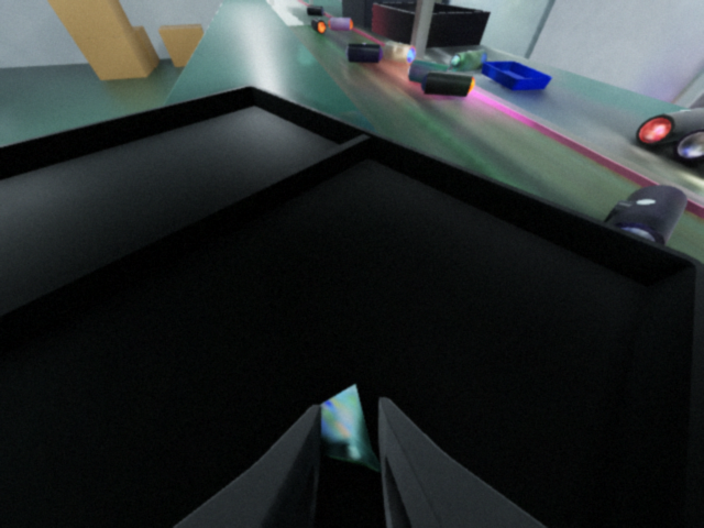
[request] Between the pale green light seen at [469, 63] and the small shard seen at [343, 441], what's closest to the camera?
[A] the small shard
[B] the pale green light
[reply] [A] the small shard
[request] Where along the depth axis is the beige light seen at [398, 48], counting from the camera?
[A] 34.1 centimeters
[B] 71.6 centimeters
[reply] [B] 71.6 centimeters
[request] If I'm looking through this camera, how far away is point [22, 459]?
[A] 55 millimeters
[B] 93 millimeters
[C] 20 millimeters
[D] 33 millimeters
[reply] [B] 93 millimeters
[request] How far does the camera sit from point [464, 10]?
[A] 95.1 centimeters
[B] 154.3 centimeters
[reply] [A] 95.1 centimeters
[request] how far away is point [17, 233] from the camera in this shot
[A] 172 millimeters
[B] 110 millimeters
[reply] [A] 172 millimeters
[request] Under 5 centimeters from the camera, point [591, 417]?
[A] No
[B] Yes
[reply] [A] No
